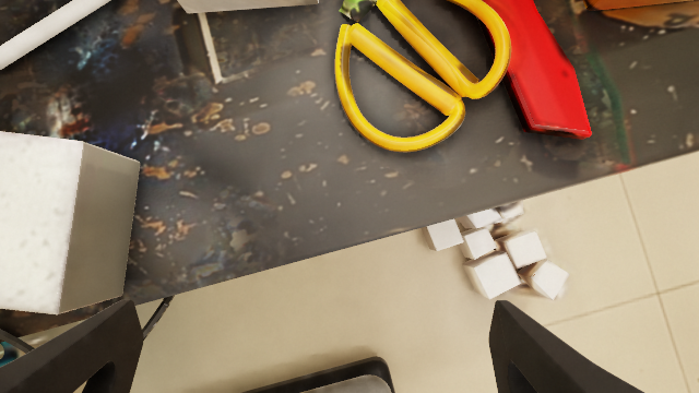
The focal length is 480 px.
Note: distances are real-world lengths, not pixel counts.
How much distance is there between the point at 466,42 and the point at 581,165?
10.2cm

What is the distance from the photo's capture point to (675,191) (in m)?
1.013

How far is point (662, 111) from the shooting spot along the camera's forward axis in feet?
0.962

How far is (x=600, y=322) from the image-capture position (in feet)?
3.267

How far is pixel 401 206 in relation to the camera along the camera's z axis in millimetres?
289

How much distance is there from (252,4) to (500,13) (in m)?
0.146

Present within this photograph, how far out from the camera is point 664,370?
0.990m

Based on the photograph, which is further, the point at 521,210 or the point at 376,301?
the point at 376,301

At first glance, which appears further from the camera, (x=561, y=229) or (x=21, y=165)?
(x=561, y=229)

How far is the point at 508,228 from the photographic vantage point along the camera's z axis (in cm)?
100.7

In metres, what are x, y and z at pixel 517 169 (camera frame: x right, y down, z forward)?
(0.101, -0.016, 0.291)

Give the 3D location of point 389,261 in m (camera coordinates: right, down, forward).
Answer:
(0.083, 0.135, 1.003)

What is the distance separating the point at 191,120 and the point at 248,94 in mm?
38

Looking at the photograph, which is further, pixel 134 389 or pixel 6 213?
pixel 134 389

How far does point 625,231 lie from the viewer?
1008 mm

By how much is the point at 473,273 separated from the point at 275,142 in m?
0.725

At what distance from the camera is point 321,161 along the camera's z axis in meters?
0.291
